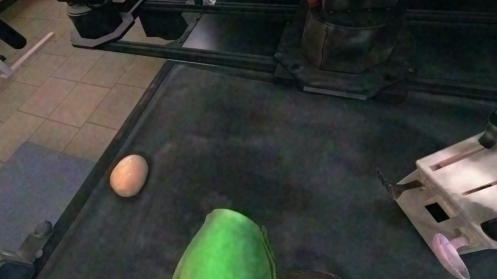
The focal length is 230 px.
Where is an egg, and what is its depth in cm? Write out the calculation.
Location: (130, 170)
Edges: (117, 193), (141, 157)
Apparent size = sqrt((141 - 117)**2 + (193 - 157)**2) = 43 px
Physical size ~ 5.6 cm
Depth = focal length * physical size / apparent size = 230 * 5.6 / 43 = 30.0 cm
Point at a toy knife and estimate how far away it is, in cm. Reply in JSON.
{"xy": [494, 232], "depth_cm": 12.5}
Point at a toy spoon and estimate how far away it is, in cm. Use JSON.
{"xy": [448, 249], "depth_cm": 19.1}
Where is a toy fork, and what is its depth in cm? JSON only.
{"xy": [398, 189], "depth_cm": 21.9}
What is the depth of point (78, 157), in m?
1.346
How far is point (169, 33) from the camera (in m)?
0.726
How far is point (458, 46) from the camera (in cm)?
38.9
